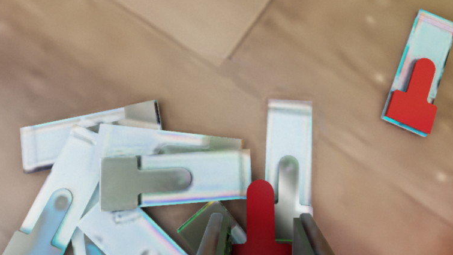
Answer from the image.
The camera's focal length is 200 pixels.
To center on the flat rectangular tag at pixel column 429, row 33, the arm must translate right.
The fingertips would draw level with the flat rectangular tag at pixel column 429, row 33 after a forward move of 46 mm.
